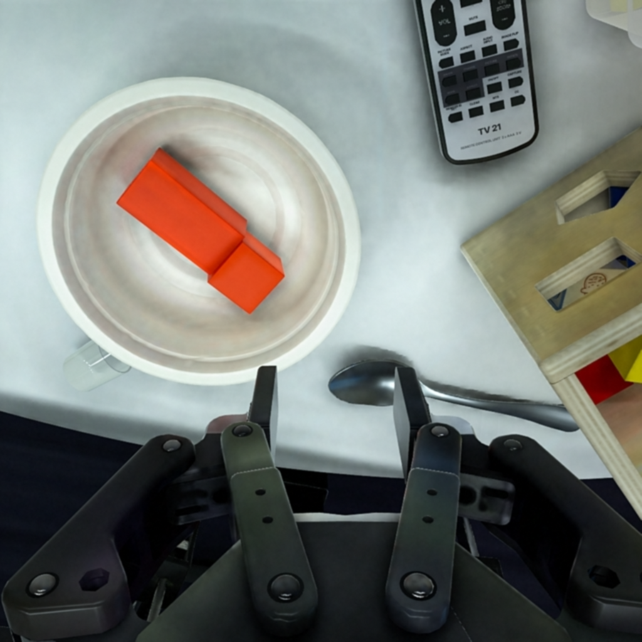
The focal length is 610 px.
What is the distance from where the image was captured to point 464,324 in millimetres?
380

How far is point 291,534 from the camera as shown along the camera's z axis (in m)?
0.127

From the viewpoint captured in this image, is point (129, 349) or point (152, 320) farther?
point (152, 320)

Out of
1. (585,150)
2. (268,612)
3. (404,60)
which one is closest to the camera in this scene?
(268,612)

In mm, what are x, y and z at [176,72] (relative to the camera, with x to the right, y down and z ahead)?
(-75, -129, 315)

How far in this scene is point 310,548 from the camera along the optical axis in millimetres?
131

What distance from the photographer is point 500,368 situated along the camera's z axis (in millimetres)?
394

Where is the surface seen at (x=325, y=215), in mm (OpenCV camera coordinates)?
(2, -56, 325)

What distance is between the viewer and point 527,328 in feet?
0.829

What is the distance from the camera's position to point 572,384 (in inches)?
9.17

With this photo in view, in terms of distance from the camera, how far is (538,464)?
15.4 cm

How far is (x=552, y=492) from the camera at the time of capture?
0.473 feet

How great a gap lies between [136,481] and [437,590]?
7.5 centimetres

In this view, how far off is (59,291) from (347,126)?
17.2 centimetres

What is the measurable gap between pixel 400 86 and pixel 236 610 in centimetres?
27.6

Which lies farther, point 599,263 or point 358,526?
point 599,263

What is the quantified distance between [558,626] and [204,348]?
0.818 feet
